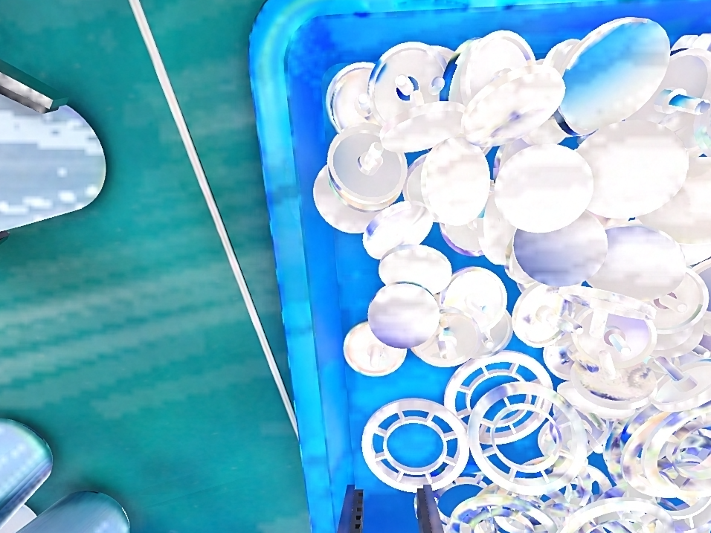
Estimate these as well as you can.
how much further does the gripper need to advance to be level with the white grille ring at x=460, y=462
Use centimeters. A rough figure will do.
The white grille ring at x=460, y=462: 3cm.
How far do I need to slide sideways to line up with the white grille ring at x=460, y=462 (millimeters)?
Approximately 40mm to the right.
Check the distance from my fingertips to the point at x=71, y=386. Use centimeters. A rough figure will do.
Approximately 18cm.
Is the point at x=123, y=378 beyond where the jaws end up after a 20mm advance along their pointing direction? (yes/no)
yes
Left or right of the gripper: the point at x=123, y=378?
Looks like left.
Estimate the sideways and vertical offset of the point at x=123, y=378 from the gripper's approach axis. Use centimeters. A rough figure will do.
It's 14cm to the left and 4cm up in the gripper's frame.
